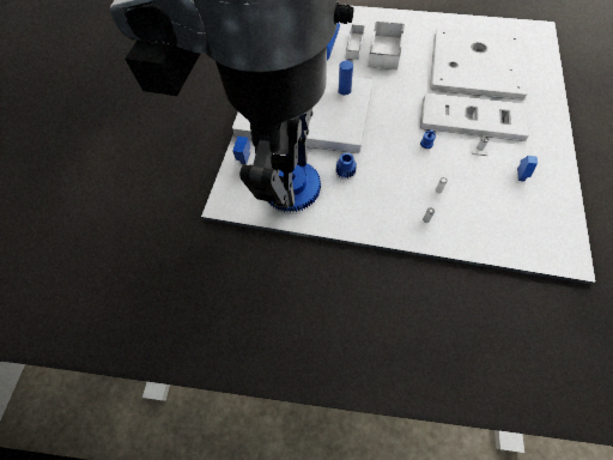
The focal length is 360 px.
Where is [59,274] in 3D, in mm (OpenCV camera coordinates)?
(-249, 45, 368)

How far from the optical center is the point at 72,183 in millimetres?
420

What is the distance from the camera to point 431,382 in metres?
0.307

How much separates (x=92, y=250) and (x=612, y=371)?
19.40 inches

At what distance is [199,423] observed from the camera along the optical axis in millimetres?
1080

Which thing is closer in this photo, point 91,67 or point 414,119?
point 414,119

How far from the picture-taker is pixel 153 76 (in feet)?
0.752

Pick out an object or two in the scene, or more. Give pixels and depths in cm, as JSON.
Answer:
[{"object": "blue block", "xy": [527, 168], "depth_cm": 37.0}, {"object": "small blue gear", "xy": [345, 159], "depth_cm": 39.3}, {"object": "blue cylinder", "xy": [349, 71], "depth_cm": 40.8}]

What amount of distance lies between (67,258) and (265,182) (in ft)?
0.823

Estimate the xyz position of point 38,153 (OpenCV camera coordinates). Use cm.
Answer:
(-32.5, -9.2, 44.3)

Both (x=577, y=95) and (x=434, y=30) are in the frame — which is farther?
(x=434, y=30)

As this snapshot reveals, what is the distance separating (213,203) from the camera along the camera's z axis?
0.391 meters

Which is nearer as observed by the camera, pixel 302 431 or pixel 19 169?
pixel 19 169

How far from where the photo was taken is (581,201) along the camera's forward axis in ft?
1.220

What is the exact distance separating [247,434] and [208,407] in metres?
0.140

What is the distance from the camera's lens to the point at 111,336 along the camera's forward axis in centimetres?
33.7

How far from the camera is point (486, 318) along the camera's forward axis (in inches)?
12.97

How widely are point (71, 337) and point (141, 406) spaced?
929mm
